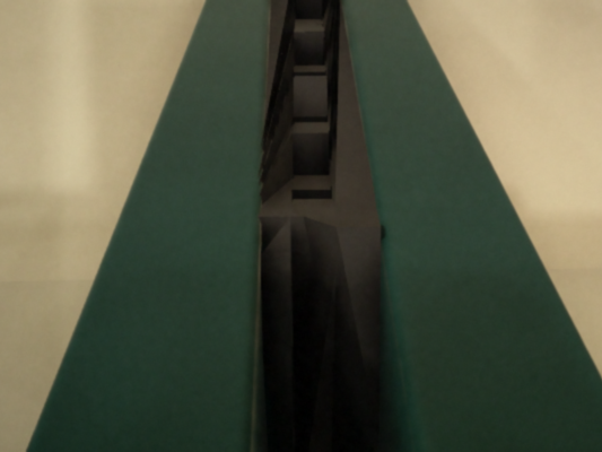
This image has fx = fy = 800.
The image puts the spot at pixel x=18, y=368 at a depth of 9.0 centimeters.
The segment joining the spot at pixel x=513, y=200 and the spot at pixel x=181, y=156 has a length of 5.5 centimeters.
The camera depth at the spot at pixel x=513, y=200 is 8.8 centimeters.
